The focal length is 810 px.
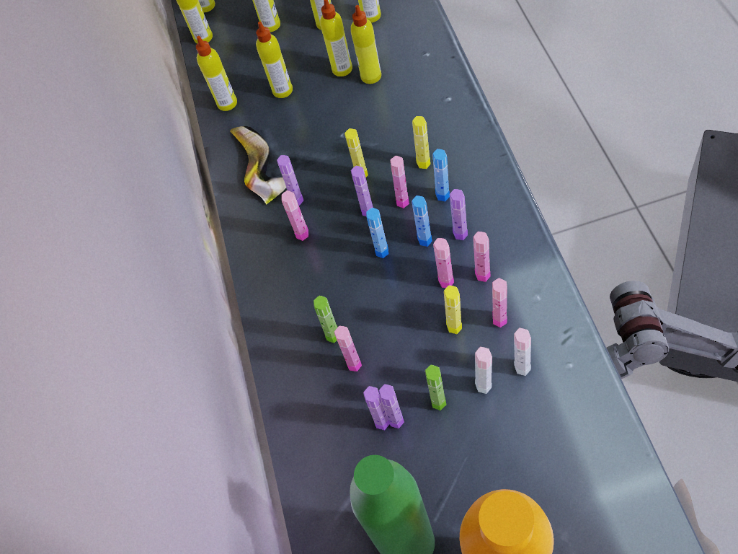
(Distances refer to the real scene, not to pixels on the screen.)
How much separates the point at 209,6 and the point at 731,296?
1.253 m

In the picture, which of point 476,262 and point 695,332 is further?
point 695,332

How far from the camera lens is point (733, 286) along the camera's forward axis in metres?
1.766

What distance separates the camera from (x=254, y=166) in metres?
0.995

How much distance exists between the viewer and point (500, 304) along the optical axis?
0.805 metres

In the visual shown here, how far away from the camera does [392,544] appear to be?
0.635 m

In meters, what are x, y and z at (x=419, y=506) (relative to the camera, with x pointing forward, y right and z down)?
(0.613, 0.038, 0.174)

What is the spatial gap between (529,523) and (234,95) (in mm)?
716

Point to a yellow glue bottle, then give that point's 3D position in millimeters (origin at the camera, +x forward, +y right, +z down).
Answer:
(334, 30), at (992, -42, -301)

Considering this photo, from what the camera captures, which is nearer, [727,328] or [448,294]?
[448,294]

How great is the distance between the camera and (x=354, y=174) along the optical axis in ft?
2.894

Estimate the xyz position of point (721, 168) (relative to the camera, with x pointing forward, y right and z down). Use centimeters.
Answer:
(191.9, 83.4, -25.7)

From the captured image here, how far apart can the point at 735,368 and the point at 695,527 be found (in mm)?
332

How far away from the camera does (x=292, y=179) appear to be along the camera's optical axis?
3.038 feet

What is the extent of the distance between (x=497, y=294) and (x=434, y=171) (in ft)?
0.594

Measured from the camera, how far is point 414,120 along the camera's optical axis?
0.907 metres

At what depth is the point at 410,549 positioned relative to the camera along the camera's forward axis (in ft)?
2.178

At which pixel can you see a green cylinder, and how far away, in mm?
(392, 490), 564 mm

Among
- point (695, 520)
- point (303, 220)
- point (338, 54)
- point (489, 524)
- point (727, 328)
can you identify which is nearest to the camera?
point (489, 524)
